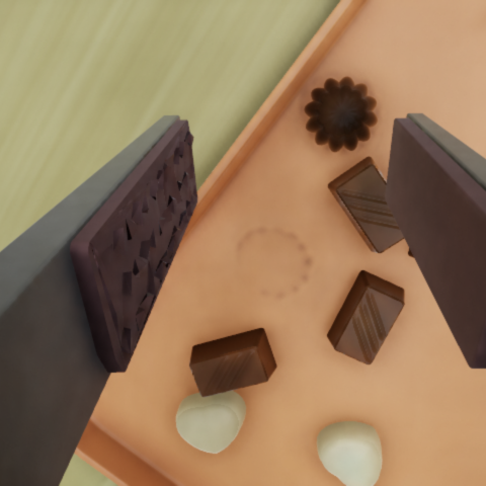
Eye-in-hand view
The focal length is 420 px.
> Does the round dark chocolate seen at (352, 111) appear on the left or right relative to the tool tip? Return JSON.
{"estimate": "right"}
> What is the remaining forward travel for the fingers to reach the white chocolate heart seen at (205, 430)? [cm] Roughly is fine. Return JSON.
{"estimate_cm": 3}
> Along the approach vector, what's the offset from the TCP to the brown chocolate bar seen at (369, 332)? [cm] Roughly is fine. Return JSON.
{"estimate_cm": 4}
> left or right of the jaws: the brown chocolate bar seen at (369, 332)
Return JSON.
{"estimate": "right"}
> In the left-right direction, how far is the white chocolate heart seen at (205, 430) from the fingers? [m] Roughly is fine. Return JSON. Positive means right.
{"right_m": -0.04}
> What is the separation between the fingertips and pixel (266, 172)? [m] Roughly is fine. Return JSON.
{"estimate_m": 0.09}
